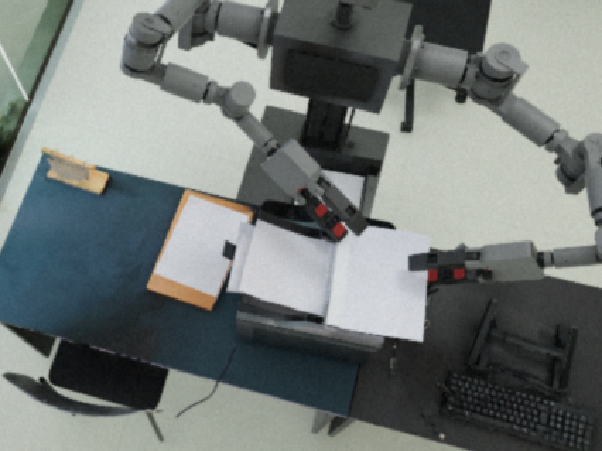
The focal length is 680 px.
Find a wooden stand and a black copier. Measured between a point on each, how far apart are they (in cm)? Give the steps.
Wooden stand: pixel (58, 171), depth ≈ 228.0 cm
Black copier: pixel (277, 330), depth ≈ 186.6 cm
Offset across the image ≈ 84.9 cm
Depth offset = 228.0 - 186.6 = 41.4 cm
Distance = sqrt(offset across the image^2 + depth offset^2) = sqrt(84.9^2 + 41.4^2) = 94.5 cm
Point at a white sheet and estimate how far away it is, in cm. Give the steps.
Pixel: (279, 256)
Edges: (280, 303), (300, 234)
Apparent span = sqrt((300 - 280)^2 + (303 - 234)^2) = 72 px
Physical span ≈ 20.8 cm
Depth = focal length * physical span / apparent span = 680 * 20.8 / 72 = 196.4 cm
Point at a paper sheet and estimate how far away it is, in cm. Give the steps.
Pixel: (194, 265)
Edges: (184, 285), (218, 205)
Apparent span = sqrt((218 - 184)^2 + (285 - 205)^2) = 87 px
Physical span ≈ 29.5 cm
Depth = focal length * physical span / apparent span = 680 * 29.5 / 87 = 230.6 cm
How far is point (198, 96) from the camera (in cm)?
167.3
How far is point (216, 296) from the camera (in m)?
2.133
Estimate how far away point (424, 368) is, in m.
2.035
